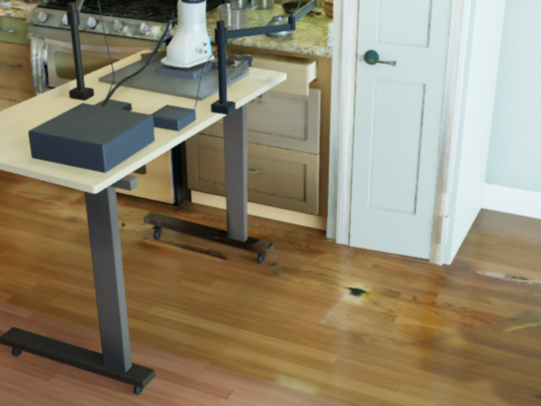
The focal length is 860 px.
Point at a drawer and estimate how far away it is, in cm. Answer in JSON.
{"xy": [283, 181], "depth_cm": 393.1}
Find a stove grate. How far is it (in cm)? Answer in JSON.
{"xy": [138, 5], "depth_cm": 410.5}
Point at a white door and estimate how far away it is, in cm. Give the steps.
Pixel: (390, 86)
Opposite edges: (354, 124), (441, 129)
Size in the image = sqrt((441 - 354)^2 + (129 - 124)^2) = 87 px
Real size: about 36.4 cm
Depth = focal length * real size / size in the image = 860 * 36.4 / 87 = 359.8 cm
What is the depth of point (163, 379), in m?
3.06
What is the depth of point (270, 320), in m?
3.38
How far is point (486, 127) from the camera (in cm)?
396.1
